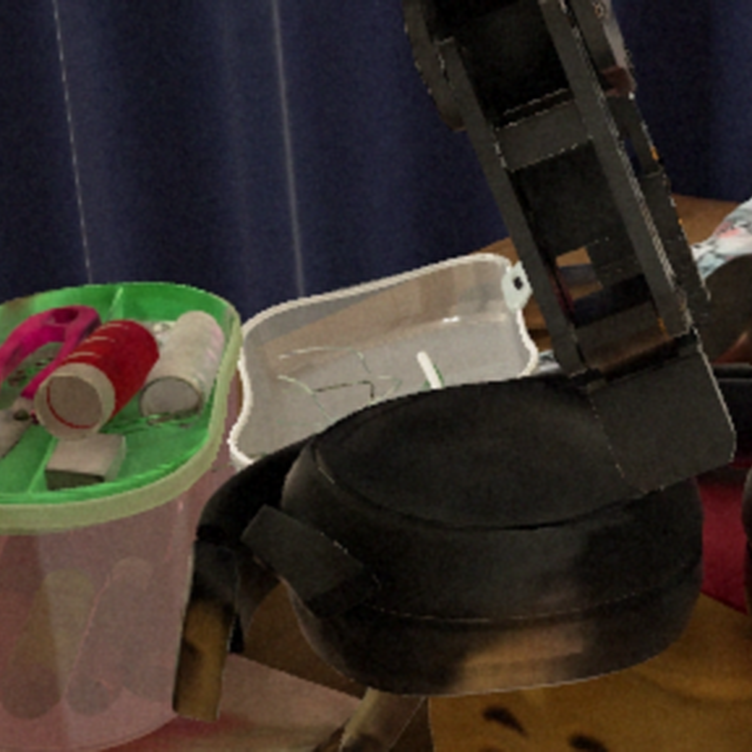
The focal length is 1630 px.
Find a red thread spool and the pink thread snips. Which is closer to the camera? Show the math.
Red thread spool: pixel (90, 395), depth ≈ 39.9 cm
Pink thread snips: pixel (48, 322), depth ≈ 44.2 cm
Comparison: 39.9 < 44.2
Closer to the camera: red thread spool
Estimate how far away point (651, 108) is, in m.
0.982
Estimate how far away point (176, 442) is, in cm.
39.0
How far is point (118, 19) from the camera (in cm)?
115.8
